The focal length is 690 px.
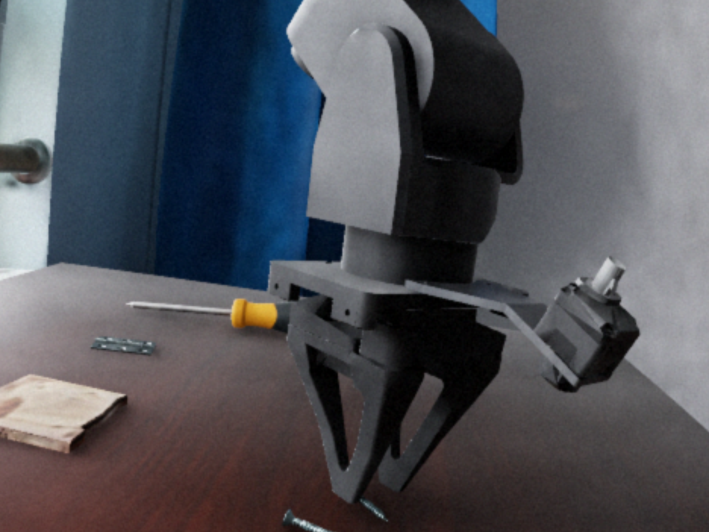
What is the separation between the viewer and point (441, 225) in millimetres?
258

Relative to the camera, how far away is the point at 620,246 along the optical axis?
160.7 centimetres

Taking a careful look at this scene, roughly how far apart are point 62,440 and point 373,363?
16.1cm

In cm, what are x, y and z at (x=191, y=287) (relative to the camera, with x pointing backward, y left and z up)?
(-77.6, 18.6, -2.4)

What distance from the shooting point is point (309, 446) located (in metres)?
0.370

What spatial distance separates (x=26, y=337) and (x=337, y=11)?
355mm

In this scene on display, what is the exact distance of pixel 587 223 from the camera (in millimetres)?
1606

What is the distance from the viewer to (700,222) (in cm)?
158.7

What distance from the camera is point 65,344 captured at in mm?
481

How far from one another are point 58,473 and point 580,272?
59.26 inches

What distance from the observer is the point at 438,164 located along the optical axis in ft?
0.838

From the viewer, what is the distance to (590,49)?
155.6 centimetres

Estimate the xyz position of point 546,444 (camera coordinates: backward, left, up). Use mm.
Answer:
(-430, -128, -112)
